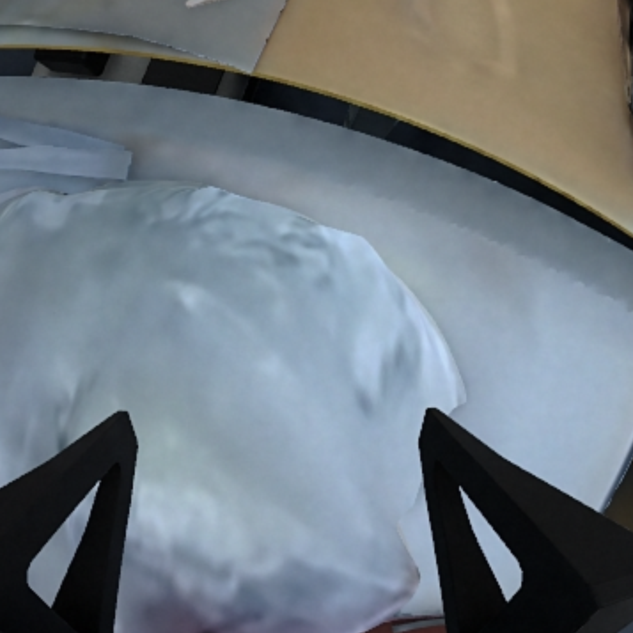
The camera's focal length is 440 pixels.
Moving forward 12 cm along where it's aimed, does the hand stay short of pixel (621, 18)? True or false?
True
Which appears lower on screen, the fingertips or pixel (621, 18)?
In the frame, the fingertips appear lower than pixel (621, 18).
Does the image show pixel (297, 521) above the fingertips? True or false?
False.
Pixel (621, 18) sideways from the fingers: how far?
Looks like 25.4 cm right.
